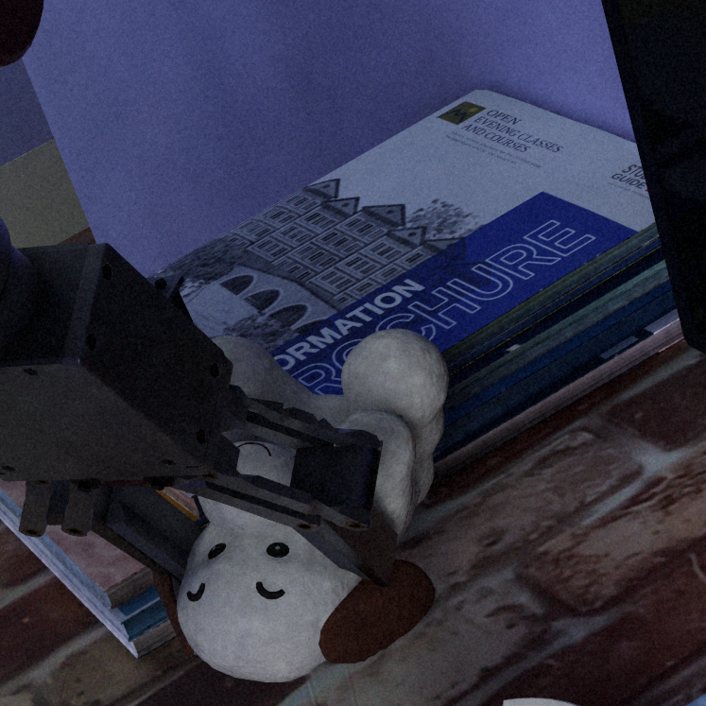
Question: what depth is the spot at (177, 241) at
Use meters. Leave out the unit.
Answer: 1.716

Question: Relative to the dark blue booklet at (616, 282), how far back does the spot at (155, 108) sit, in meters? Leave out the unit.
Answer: 0.612

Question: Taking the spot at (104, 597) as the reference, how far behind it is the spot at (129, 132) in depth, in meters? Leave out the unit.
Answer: 0.751

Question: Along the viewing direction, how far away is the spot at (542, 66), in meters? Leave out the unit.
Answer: 1.125

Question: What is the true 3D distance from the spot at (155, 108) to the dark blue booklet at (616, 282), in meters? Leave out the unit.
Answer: 0.679

